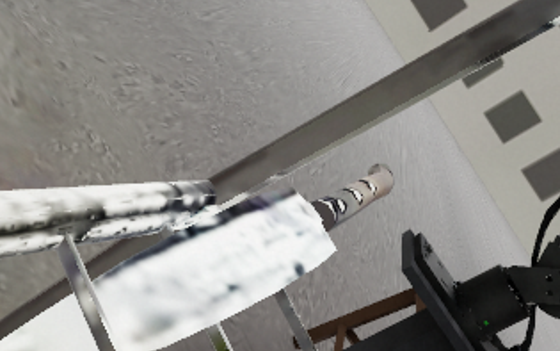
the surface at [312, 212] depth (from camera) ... 0.284 meters
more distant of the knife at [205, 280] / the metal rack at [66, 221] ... the knife
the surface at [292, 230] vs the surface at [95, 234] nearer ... the surface at [95, 234]
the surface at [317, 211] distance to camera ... 0.288 meters
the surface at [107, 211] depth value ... 0.175 meters
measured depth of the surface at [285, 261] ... 0.242 meters
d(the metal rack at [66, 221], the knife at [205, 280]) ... 0.060 meters
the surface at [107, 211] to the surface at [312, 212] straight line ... 0.133 meters
